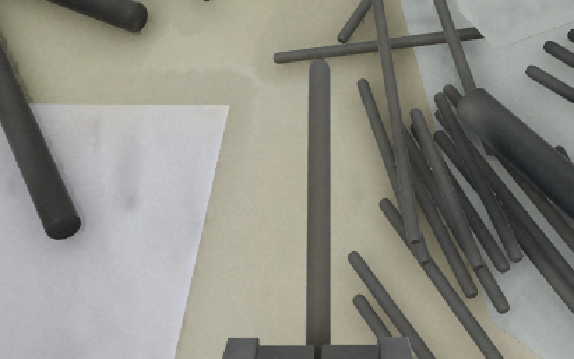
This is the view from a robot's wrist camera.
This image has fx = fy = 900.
extra depth of the spot at (115, 136) over the spot at (363, 274) = 54 millimetres
the spot at (317, 122) range from camera = 146 millimetres
distance camera to the spot at (482, 351) = 223 millimetres
depth to the spot at (323, 140) = 145 millimetres
distant one of the spot at (446, 242), the spot at (48, 292) = the spot at (48, 292)
